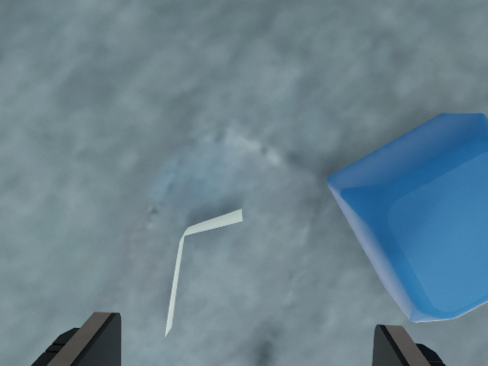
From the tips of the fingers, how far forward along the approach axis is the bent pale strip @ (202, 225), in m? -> 0.082
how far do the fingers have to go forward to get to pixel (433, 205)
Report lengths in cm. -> 3.1
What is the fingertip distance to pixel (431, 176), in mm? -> 85
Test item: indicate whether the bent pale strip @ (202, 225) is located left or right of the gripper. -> left
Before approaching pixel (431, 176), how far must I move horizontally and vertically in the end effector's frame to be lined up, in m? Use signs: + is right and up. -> +0.062, +0.047
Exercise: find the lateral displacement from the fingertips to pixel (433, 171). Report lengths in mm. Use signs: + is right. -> +63
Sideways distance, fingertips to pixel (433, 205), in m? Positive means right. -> +0.063
